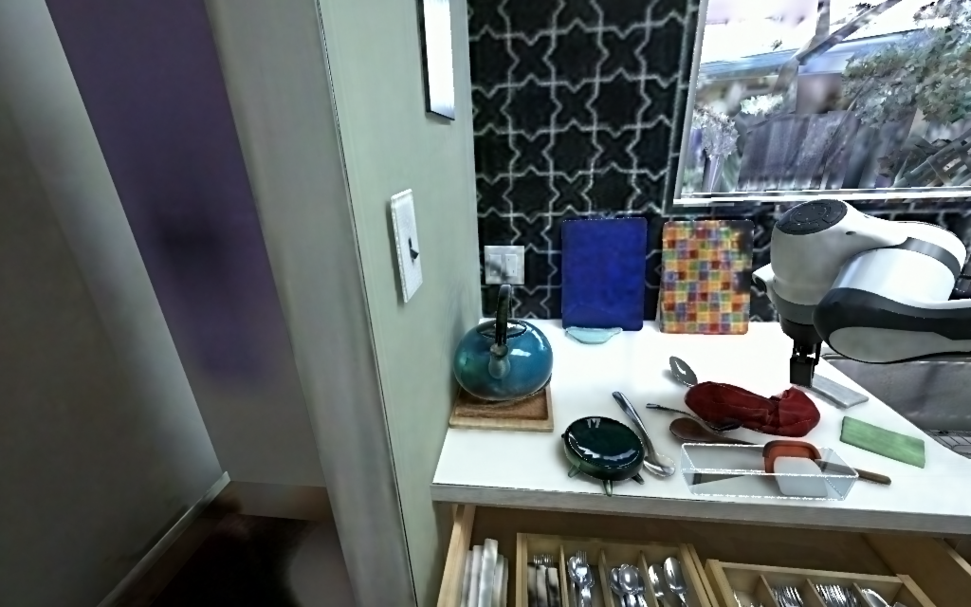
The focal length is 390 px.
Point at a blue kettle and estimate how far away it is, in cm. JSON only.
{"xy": [522, 362], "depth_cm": 73.4}
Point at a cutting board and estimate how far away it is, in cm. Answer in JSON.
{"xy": [589, 300], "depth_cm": 111.6}
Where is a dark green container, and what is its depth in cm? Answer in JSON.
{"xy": [592, 440], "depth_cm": 67.9}
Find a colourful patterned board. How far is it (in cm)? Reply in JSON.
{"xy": [723, 254], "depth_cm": 105.0}
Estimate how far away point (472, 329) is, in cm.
82.2
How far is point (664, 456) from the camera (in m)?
0.661
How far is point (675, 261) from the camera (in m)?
1.067
